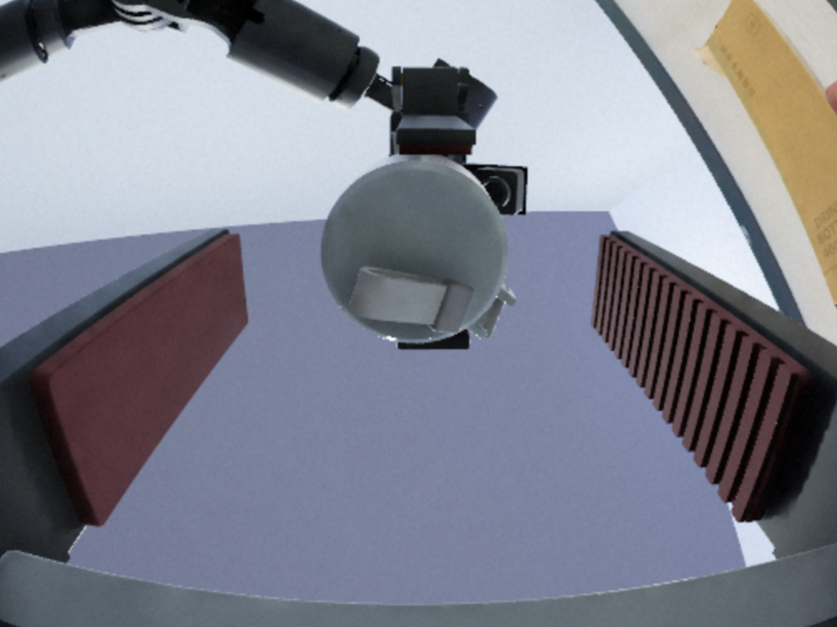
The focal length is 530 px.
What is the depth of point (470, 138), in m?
0.146
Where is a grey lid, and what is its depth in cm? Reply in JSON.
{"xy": [383, 245], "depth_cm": 14.1}
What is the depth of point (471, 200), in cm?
13.7
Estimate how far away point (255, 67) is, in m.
0.393
